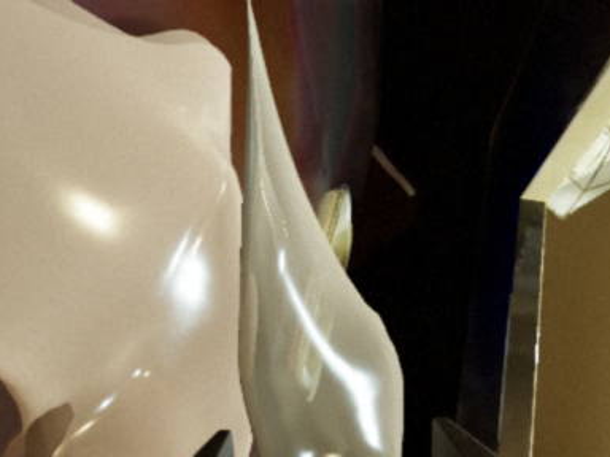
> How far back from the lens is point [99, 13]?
130 millimetres
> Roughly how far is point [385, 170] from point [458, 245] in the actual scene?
191 millimetres
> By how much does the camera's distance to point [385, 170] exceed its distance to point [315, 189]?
413 millimetres
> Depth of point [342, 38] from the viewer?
435 millimetres
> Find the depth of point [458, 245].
777 millimetres
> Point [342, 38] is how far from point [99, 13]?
340 millimetres
